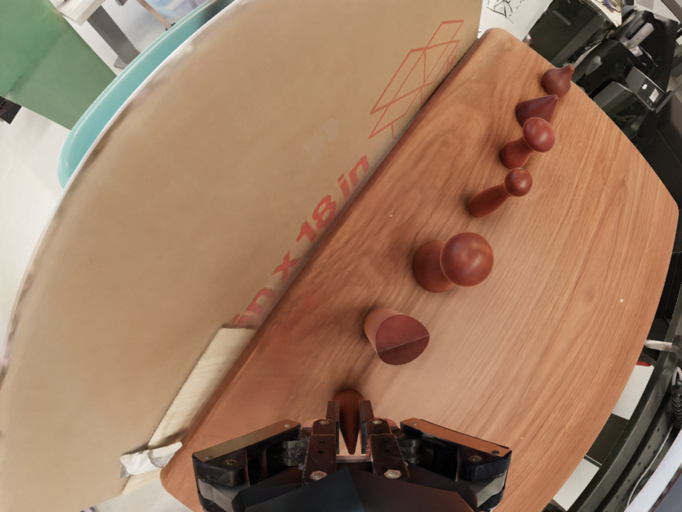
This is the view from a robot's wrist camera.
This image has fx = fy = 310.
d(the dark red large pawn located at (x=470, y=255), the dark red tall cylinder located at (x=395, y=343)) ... 59 millimeters
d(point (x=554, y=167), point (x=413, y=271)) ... 173 millimeters
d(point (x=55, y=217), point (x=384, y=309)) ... 180 millimeters
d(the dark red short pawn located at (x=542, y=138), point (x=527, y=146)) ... 18 millimeters
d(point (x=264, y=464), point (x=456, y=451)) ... 86 millimeters
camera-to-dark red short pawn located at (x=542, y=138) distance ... 177 millimeters
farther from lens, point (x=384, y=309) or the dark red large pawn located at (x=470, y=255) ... Point (x=384, y=309)
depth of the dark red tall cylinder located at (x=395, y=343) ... 144 millimeters
